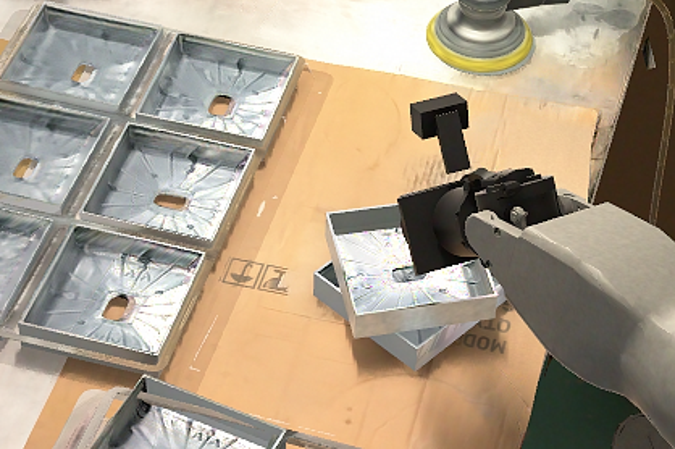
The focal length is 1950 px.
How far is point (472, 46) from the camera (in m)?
2.050
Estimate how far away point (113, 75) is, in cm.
200.1
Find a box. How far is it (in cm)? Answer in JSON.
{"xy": [194, 57], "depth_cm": 202.4}
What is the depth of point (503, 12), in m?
2.049
